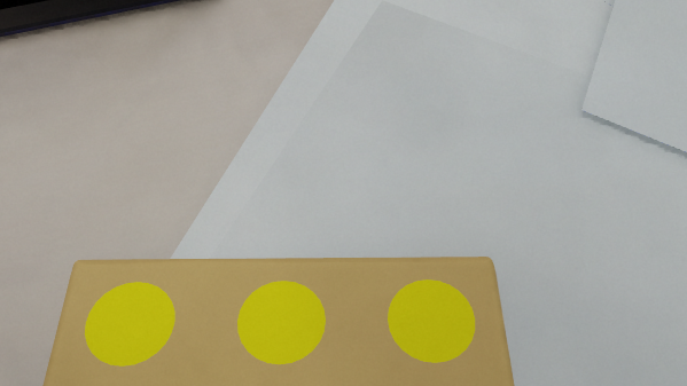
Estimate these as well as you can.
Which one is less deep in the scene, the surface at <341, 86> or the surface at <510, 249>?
surface at <510, 249>
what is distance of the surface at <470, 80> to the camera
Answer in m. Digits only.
0.224
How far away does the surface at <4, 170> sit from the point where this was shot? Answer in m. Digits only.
0.203
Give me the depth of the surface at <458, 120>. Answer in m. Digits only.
0.214
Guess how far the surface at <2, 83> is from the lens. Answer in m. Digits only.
0.224
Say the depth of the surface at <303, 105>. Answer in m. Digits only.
0.217
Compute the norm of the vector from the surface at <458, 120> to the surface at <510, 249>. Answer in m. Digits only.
0.051
